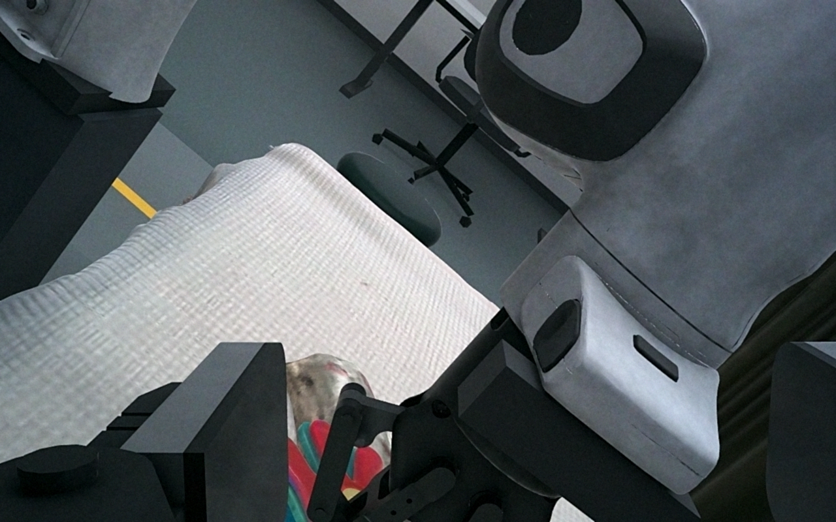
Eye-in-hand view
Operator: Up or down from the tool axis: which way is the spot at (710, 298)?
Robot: It's down.
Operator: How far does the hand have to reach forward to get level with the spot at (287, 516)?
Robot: It's 34.3 cm.
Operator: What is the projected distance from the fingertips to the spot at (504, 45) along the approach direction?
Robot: Around 28.0 cm forward.
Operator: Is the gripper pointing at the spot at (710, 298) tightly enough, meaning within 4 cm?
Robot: No
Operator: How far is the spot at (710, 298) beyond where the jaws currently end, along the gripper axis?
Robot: About 22.0 cm.
